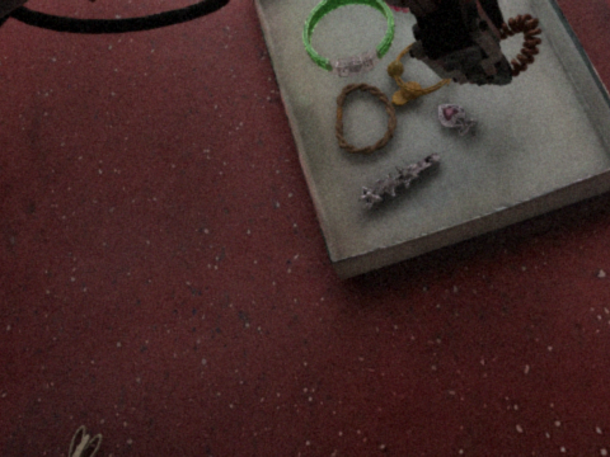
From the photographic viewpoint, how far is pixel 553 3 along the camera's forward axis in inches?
17.77

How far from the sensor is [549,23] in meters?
0.47

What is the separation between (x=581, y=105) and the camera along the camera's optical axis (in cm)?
45.0

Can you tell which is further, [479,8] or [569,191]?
[569,191]

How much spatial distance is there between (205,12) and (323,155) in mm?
242

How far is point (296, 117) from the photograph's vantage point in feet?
1.67

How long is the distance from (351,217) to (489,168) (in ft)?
0.35

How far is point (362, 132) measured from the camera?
48.9cm

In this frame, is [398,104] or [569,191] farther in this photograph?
[398,104]

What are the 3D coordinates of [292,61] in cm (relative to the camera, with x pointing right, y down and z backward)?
(-1.0, -14.0, -53.1)

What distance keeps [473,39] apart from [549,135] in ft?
0.52

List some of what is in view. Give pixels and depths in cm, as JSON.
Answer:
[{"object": "green bangle", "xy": [365, 62], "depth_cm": 49.5}, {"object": "beige rabbit hair clip", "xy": [85, 438], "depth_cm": 44.7}, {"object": "brown spiral hair tie", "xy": [519, 27], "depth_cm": 41.4}, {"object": "yellow hair tie", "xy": [412, 90], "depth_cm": 47.6}, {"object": "silver heart jewelry", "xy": [449, 112], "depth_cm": 46.6}, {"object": "brown braided hair tie", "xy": [341, 142], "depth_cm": 48.2}]

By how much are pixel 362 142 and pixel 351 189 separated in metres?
0.04

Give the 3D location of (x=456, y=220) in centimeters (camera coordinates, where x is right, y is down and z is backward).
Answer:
(10.7, -0.6, -44.2)

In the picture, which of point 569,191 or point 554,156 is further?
point 554,156

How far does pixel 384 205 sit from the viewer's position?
46.1 centimetres

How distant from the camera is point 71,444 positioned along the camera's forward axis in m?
0.45

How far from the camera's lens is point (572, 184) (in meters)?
0.40
